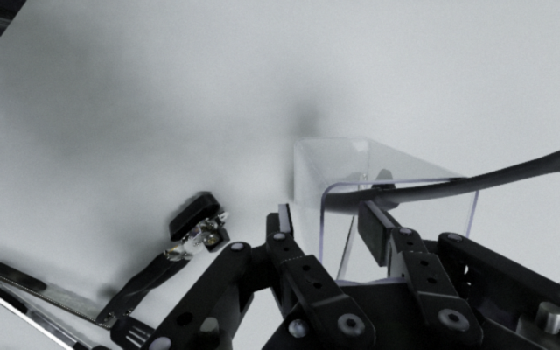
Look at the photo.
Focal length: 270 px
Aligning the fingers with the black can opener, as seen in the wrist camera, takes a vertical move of 120 mm down.
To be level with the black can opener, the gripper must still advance 125 mm.
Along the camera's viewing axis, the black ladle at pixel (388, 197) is 209 mm out.
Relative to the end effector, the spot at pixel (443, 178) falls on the right.
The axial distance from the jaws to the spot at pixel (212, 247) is 148 mm.
